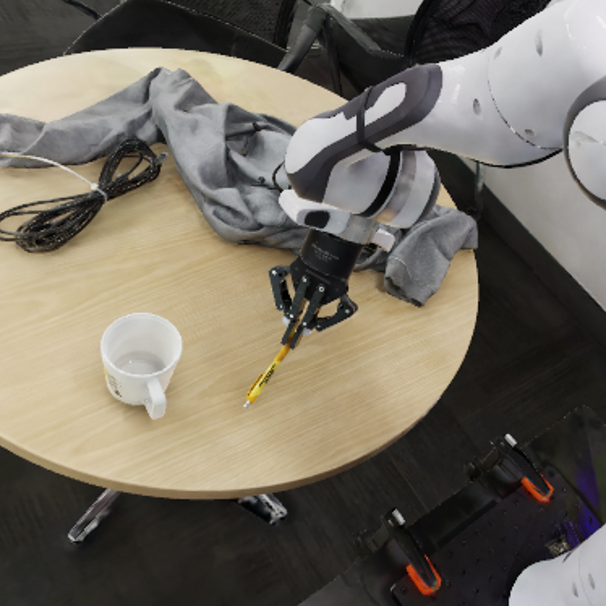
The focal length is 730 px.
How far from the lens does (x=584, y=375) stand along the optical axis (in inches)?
86.10

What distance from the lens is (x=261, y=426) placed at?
101.0cm

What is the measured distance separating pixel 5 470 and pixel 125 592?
370mm

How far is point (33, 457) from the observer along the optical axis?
0.94 metres

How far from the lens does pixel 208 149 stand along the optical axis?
3.956 ft

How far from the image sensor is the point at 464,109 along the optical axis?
2.023 feet

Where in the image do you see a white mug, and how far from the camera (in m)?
[135,339], 1.000 m

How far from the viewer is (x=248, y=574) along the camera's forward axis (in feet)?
5.39

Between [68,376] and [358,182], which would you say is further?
[68,376]

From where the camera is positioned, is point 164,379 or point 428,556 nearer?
point 428,556

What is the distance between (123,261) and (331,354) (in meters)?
0.34

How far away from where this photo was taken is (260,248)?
1201mm

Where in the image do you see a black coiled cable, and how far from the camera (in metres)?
[65,224], 1.128 metres

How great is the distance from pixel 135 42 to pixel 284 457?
1295 millimetres

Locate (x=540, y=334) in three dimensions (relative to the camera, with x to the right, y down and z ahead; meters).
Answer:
(0.757, 0.101, 2.253)

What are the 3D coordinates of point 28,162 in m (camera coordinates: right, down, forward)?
(-0.410, -0.216, 1.173)

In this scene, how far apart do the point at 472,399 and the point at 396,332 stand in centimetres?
97.7

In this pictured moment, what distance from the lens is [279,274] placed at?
1.00 meters

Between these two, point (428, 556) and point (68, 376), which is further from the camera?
point (68, 376)
